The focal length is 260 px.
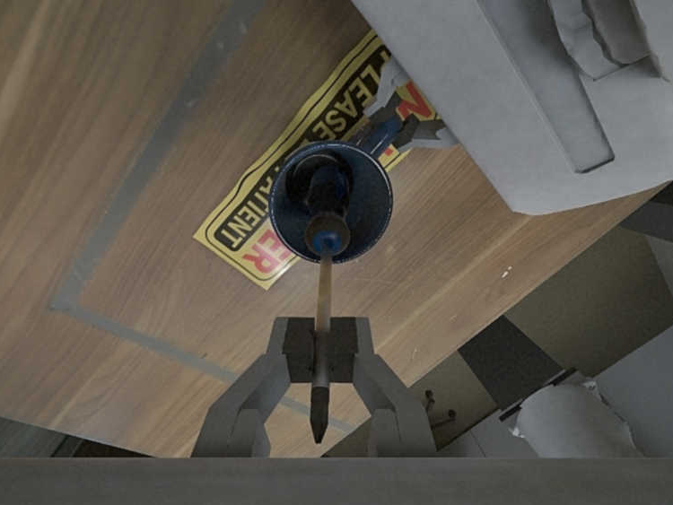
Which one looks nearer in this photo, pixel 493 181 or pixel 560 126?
pixel 560 126

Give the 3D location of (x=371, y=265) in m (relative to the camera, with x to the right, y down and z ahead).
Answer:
(0.042, 0.016, 0.315)

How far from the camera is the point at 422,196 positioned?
0.286m

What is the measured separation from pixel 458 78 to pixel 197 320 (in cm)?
34.1

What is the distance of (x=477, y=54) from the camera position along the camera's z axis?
0.108 m

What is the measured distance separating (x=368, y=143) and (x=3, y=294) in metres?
0.397

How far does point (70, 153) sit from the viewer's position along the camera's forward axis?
0.220m

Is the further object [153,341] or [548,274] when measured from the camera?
[548,274]

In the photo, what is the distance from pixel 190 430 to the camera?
1.306ft

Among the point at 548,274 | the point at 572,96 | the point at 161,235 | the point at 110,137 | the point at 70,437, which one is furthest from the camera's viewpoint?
the point at 70,437

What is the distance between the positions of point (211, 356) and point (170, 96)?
29.9cm

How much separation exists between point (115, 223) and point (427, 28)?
30.0 cm

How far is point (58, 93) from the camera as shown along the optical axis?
20.2cm

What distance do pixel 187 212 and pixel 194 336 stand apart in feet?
0.539

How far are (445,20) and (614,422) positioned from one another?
65.1cm

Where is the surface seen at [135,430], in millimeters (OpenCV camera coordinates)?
(-300, 264, 380)

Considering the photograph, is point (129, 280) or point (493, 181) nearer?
point (493, 181)

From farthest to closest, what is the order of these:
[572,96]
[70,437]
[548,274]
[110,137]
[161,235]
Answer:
[70,437] > [548,274] > [161,235] > [110,137] > [572,96]

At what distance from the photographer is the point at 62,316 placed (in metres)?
0.284

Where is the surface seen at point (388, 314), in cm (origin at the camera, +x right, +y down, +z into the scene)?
(7.1, 8.5, 35.4)

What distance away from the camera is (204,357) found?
0.340m

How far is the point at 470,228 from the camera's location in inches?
12.33

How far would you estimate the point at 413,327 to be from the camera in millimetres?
372
